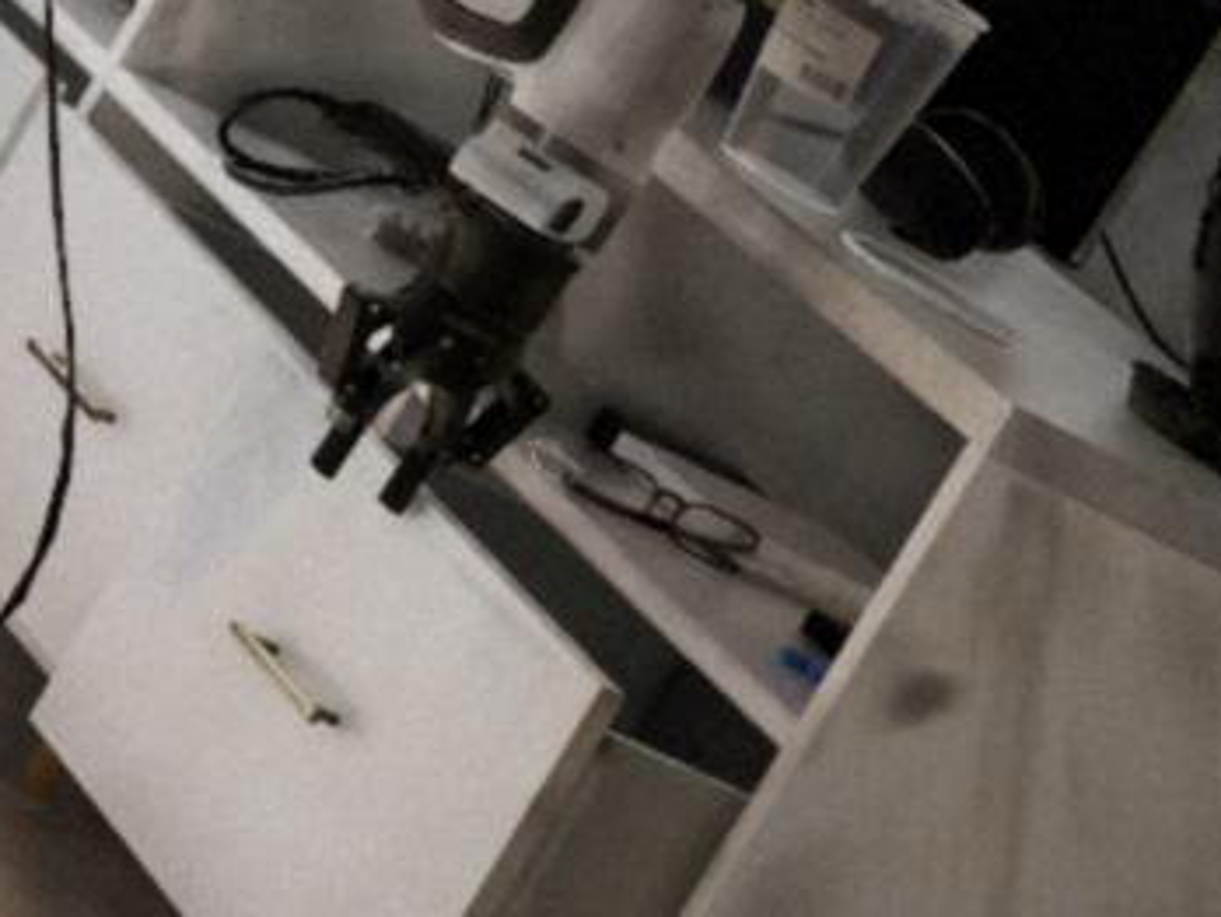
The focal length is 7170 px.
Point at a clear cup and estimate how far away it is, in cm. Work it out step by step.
Location: (851, 96)
Endpoints: (767, 35), (912, 118)
Apparent size = sqrt((912 - 767)**2 + (118 - 35)**2) = 167 px
True size ~ 9.6 cm
Distance from the camera = focal length * true size / apparent size = 7170 * 9.6 / 167 = 412.2 cm
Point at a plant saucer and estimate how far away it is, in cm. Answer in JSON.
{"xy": [1159, 404], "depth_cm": 399.6}
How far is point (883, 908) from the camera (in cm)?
385.9
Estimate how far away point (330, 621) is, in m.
4.015
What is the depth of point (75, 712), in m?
4.213
